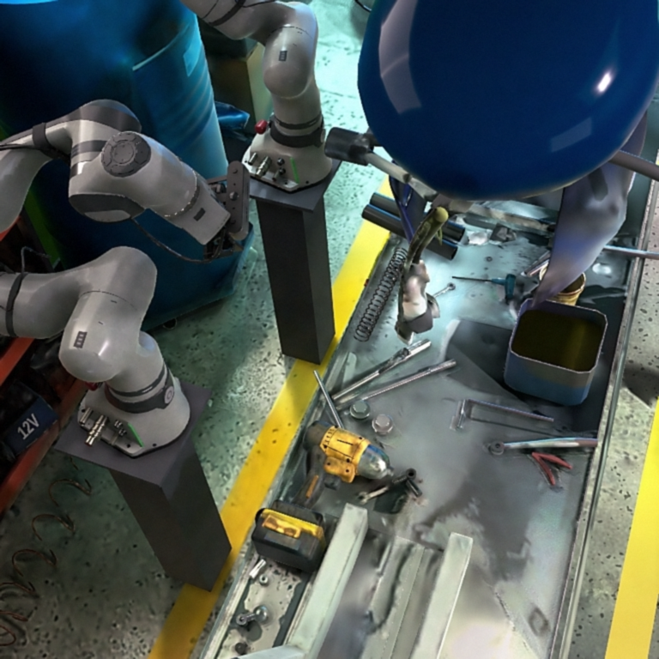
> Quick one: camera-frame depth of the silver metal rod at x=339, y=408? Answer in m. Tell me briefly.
About 1.7 m from the camera.
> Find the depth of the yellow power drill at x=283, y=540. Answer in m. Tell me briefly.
Roughly 1.5 m.
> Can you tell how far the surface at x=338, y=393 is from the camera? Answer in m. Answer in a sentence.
It's roughly 1.7 m from the lens.
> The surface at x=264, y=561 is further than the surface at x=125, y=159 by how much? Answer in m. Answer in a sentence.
It's 0.3 m deeper.
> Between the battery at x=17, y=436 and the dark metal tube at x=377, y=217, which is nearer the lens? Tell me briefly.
Looks like the dark metal tube.
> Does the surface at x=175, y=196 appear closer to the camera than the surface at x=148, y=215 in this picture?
yep
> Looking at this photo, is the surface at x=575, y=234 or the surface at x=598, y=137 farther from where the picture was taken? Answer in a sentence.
It's the surface at x=575, y=234.
